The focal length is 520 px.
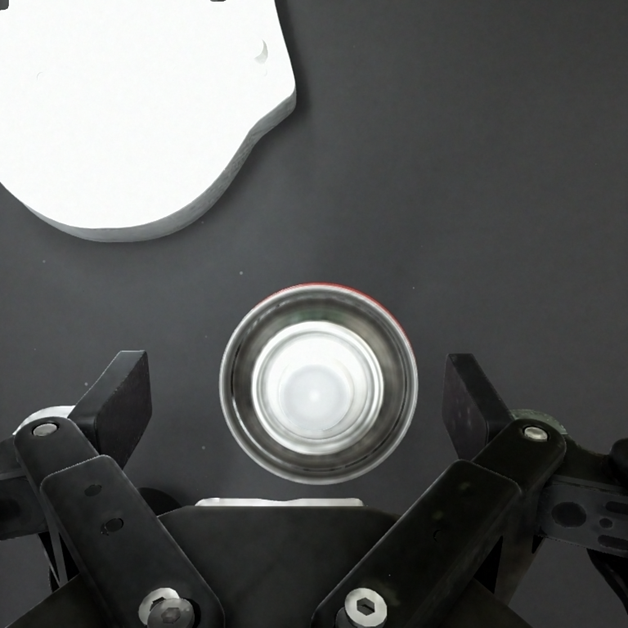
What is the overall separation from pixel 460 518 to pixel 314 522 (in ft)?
0.077

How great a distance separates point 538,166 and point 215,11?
0.183 meters

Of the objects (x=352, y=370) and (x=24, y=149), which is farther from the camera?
(x=24, y=149)

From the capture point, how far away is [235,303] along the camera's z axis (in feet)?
0.905

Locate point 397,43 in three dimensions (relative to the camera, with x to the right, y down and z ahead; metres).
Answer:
(0.045, -0.144, 0.278)

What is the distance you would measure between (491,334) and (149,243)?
187 mm

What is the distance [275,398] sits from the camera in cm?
11.7

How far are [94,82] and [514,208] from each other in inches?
8.84

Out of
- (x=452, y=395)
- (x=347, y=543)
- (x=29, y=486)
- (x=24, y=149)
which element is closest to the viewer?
(x=347, y=543)

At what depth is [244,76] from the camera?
25.9cm

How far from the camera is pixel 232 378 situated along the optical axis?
13.6cm

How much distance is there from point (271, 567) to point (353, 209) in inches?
8.69

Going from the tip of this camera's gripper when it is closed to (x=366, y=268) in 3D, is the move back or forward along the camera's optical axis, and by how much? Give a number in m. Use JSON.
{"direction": "forward", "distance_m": 0.110}

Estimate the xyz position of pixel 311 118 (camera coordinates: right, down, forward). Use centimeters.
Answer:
(-0.2, -10.5, 27.8)

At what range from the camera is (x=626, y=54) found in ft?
0.896

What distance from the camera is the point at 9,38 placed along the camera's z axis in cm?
26.5

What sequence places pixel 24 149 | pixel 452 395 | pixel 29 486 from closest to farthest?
1. pixel 29 486
2. pixel 452 395
3. pixel 24 149

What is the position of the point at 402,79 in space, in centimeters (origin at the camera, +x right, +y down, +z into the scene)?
(4.7, -12.5, 27.7)

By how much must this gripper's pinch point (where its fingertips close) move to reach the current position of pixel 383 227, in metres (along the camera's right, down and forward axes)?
(0.042, -0.060, 0.110)

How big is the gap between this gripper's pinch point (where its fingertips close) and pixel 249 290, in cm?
11.8

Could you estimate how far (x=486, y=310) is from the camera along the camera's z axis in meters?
0.271

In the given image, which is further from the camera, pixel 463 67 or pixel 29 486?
pixel 463 67

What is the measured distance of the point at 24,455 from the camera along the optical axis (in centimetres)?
9.9

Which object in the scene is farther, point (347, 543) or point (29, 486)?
point (29, 486)

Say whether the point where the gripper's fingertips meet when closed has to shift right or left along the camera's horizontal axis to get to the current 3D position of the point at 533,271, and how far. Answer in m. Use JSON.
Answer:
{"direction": "right", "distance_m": 0.120}

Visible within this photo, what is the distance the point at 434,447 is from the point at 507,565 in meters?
0.183

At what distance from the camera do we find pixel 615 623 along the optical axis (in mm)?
263
